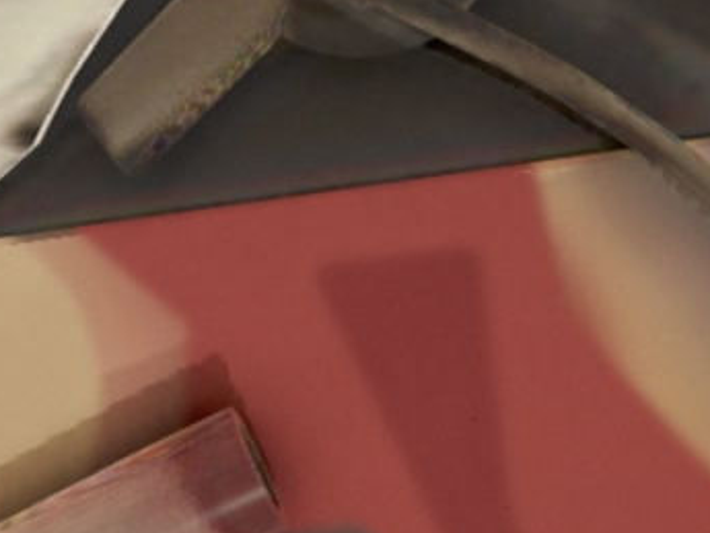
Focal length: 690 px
Find the depth of the point at (704, 101). (Unit: metres) Return JSON.
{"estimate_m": 0.083}
How long would a straight line from the point at (54, 464) to the point at (108, 89) be? (Unit: metres) Return JSON.
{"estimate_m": 0.038}
Say the depth of the point at (443, 46). (Unit: metres) Return JSON.
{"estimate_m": 0.082}
what depth is the point at (101, 245) at
(Unit: metres) Return JSON.
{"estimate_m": 0.070}
Work out how far the point at (108, 89) is from the camera's viewpoint. (Unit: metres) Return JSON.
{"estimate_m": 0.069}
